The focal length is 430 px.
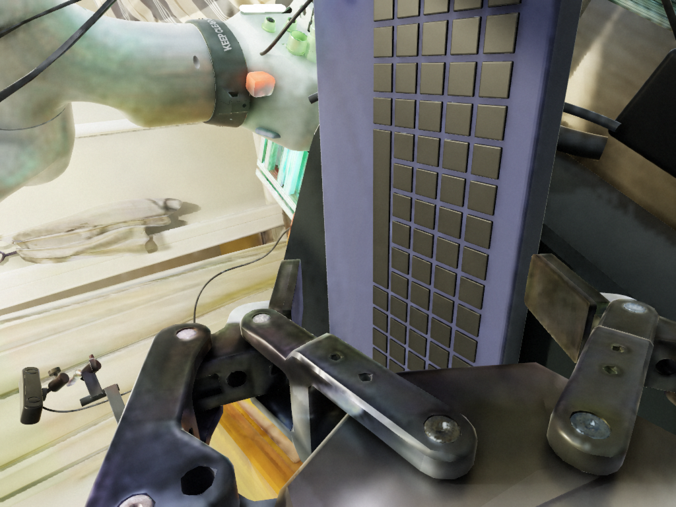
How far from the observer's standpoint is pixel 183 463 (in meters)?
0.072

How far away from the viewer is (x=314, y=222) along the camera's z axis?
408 millimetres

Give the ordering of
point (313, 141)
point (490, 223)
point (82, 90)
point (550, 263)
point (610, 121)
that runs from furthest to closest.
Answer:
point (82, 90)
point (313, 141)
point (610, 121)
point (490, 223)
point (550, 263)

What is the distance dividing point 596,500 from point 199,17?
1.269 meters

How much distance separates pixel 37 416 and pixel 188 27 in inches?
28.53

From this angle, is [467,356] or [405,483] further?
[467,356]

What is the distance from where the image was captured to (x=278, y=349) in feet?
0.328

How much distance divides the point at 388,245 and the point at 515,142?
0.375 feet

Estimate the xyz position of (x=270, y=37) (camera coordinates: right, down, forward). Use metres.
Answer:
(-0.078, -0.252, 0.497)

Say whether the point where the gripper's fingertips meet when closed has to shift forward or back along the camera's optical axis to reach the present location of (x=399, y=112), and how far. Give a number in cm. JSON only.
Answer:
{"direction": "forward", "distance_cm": 7.8}

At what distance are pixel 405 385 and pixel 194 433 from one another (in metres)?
0.047

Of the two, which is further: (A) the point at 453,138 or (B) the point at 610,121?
(B) the point at 610,121

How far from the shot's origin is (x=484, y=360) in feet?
0.830

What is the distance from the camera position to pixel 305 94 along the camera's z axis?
1.594 feet

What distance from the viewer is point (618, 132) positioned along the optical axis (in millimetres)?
311

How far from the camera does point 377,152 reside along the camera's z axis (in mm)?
274

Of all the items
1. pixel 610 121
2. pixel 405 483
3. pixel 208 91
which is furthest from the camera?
pixel 208 91

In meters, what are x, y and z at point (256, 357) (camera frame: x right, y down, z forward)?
(-0.021, 0.027, 0.111)

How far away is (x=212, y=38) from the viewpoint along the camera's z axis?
1.556 feet

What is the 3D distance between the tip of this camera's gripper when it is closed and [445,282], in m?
0.095

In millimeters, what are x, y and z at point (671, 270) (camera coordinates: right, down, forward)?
(216, 11, 276)

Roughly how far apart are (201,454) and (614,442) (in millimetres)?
69

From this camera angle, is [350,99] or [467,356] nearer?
[467,356]

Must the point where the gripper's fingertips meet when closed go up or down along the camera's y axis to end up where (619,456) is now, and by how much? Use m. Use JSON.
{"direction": "down", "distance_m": 0.028}

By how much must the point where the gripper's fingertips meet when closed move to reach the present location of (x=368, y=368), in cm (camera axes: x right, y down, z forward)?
(-2.3, 1.9, -8.5)

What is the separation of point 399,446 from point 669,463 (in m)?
0.047

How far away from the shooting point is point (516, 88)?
19.2 centimetres
